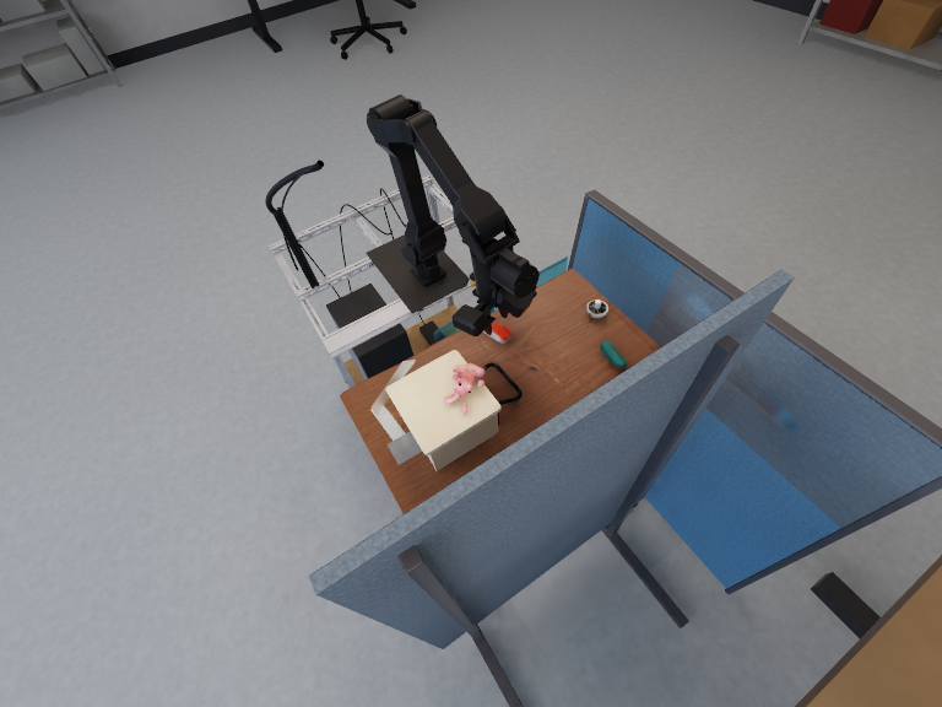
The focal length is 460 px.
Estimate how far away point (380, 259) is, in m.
1.142
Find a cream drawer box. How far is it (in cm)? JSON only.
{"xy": [413, 399], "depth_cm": 78.8}
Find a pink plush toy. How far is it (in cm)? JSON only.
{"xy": [470, 371], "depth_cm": 78.1}
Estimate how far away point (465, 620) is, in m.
0.913
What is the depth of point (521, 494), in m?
0.598
